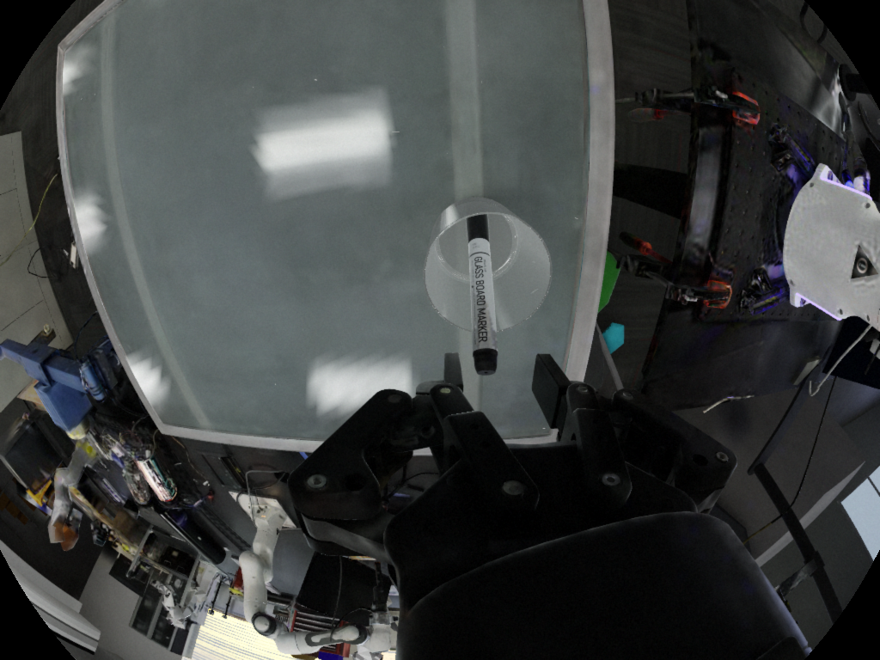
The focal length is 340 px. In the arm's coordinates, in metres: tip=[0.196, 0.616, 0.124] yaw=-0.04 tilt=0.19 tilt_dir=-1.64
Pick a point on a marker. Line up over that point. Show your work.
Marker: at (485, 289)
Spot straight below the gripper: (487, 329)
Gap right in the picture ≈ -0.001 m
Gap up in the picture ≈ 0.017 m
Picture right, in the arm's axes = (cos(yaw), sin(yaw)) = (cos(-0.04), sin(-0.04)) = (0.999, -0.040)
Picture up, in the arm's axes = (-sin(yaw), cos(yaw)) = (0.040, 0.999)
Move = gap right × picture right + gap up × picture up = -0.001 × (0.999, -0.040) + 0.017 × (0.040, 0.999) = (0.000, 0.017) m
Target = tip + move = (0.196, 0.616) + (0.000, 0.017) = (0.196, 0.633) m
Distance to move = √(0.000² + 0.017²) = 0.017 m
Lined up to begin with (within 0.02 m)? 0.017 < 0.02, so yes
